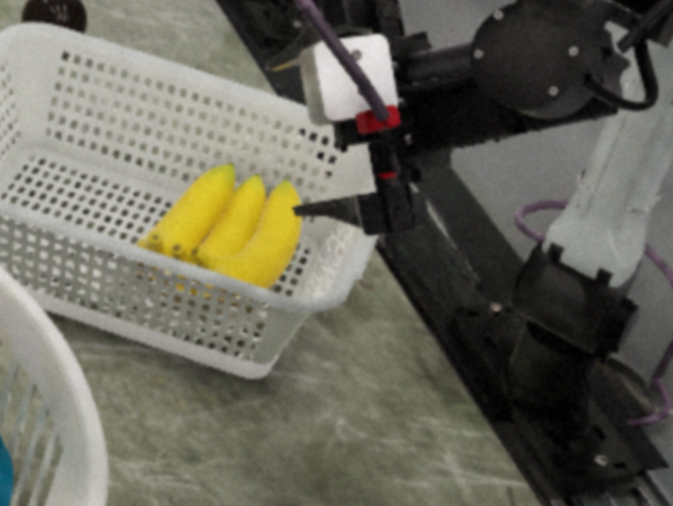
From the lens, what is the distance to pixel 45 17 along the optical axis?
1.60 m

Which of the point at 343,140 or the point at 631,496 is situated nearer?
the point at 343,140

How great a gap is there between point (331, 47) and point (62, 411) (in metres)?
0.32

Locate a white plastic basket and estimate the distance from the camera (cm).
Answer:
(37, 64), 146.9 cm

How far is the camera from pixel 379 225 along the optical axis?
0.94 meters

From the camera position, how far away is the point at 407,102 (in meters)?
0.95

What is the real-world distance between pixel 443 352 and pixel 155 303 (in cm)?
25.7

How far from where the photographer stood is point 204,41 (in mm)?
1723

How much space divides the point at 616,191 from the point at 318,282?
260 millimetres

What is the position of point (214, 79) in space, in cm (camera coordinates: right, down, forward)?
(-10.2, -14.5, 145.9)

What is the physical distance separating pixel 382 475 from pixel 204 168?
0.38 m

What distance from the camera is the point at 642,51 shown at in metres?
0.93

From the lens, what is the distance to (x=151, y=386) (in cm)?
130.2

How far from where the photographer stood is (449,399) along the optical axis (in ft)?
4.50

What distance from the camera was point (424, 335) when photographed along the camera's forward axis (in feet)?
4.69

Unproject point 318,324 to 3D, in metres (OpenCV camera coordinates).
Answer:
(-0.015, 0.057, 1.408)
